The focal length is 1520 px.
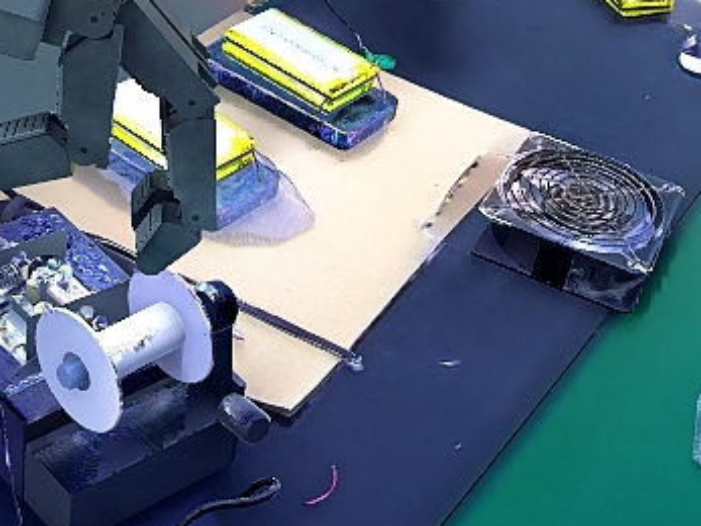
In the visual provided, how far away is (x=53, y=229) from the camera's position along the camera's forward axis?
3.087 ft

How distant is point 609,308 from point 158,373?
358 mm

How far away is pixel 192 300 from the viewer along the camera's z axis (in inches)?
31.50

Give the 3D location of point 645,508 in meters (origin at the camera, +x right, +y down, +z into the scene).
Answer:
(0.183, 0.152, 0.935)

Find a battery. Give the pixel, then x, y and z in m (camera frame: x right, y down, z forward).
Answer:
[267, 51], at (-0.064, -0.163, 1.180)

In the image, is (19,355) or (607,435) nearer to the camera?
(19,355)

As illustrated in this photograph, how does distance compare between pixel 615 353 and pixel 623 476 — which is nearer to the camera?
pixel 623 476

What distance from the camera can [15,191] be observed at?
103.4cm

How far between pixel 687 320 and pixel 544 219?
129 millimetres

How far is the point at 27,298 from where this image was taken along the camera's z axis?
0.880 meters

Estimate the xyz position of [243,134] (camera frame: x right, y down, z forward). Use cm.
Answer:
(-7.6, -9.1, 108.8)

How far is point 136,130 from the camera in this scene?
107.5 centimetres

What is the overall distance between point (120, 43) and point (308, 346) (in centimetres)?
43.1

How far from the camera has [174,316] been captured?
0.813 metres

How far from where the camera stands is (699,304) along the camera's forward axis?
110.5 cm

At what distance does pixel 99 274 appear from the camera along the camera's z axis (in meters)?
0.916

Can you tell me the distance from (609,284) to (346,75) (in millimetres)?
260

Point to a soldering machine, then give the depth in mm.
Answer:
[41, 385], 839 mm
